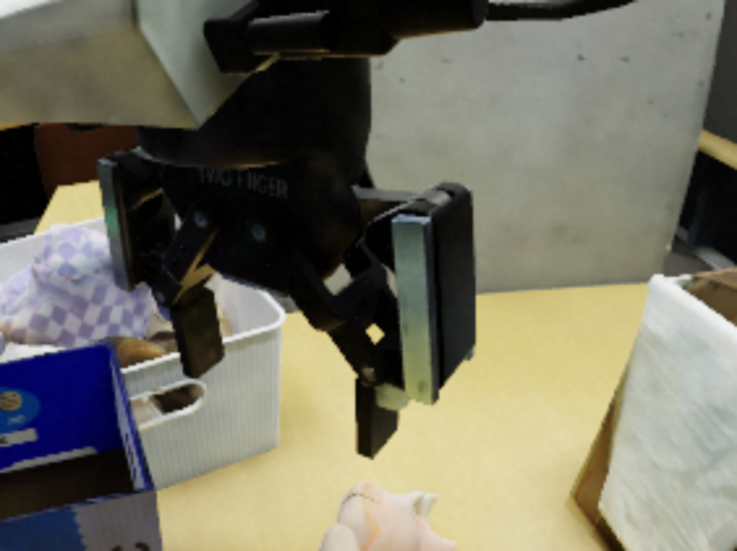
deeper object, pixel (571, 137) vs the white cloth at pixel (701, 447) = pixel (571, 137)
pixel (37, 301)-to-pixel (516, 150) depth gap (m) = 0.370
closer one (pixel (610, 176), pixel (66, 515)) = pixel (66, 515)
